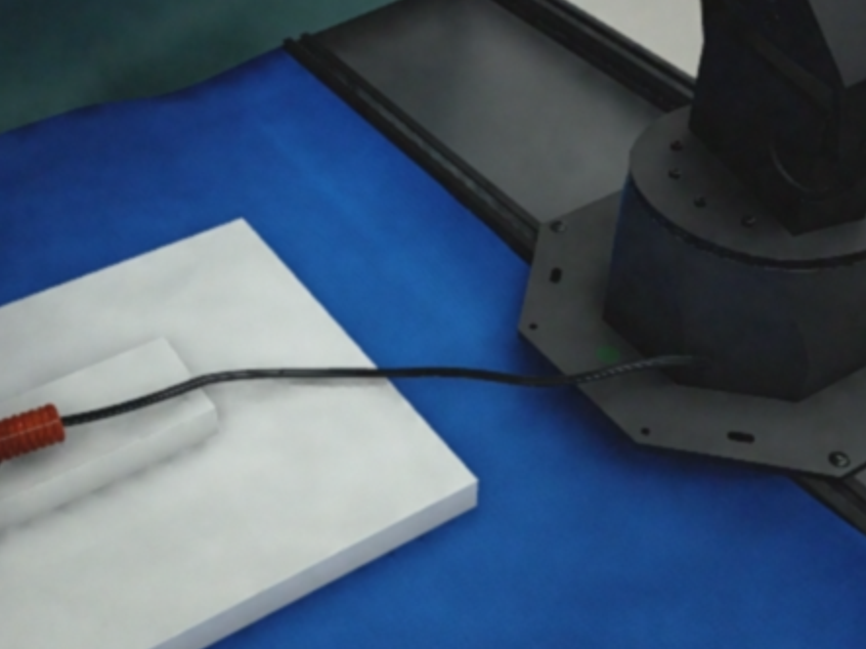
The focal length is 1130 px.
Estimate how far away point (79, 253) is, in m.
0.617
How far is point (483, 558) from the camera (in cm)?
46.7
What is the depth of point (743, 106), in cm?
46.9
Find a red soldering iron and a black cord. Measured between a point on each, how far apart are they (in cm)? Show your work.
Red soldering iron: pixel (36, 427), depth ≈ 45.6 cm
Black cord: pixel (366, 374), depth ≈ 51.5 cm
Offset in the image plane ≈ 13.3 cm
Depth offset = 51.5 − 45.6 = 5.9 cm
Straight-line distance = √(offset in the image plane² + depth offset²) = √(13.3² + 5.9²) = 14.5 cm
